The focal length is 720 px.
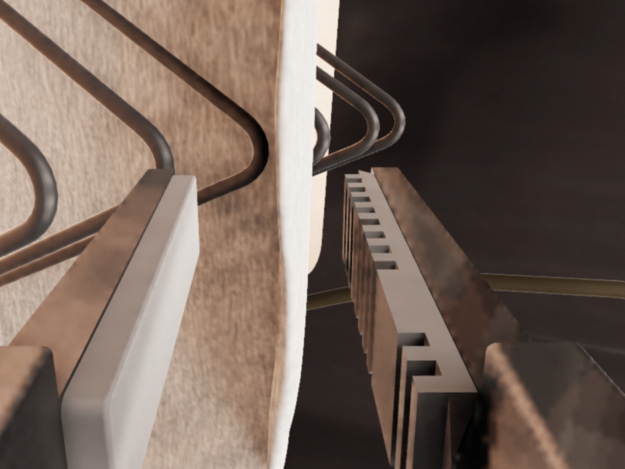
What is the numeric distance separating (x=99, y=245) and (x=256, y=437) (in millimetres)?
145

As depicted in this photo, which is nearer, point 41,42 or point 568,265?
point 41,42

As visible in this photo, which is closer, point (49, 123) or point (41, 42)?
point (41, 42)

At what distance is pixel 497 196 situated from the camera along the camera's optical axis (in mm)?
1548

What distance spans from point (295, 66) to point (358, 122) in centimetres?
150.5

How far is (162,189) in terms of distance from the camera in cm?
8.7

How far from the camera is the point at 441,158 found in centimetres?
155.4

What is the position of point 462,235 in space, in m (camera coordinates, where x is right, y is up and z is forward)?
(0.325, -0.003, 1.582)

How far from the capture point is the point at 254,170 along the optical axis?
6.18 inches

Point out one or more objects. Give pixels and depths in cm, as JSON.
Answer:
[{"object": "black wire rack", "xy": [34, 254], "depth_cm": 14.8}]

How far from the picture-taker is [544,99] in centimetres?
145.1

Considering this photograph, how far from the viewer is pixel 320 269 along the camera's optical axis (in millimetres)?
1747

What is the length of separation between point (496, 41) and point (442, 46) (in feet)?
0.365

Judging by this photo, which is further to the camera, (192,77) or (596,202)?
(596,202)

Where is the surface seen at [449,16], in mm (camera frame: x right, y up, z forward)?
(279, 444, 1482)

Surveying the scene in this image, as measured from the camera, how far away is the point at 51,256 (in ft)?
0.631

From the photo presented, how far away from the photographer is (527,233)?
5.016 feet

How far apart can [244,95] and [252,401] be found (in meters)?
0.084
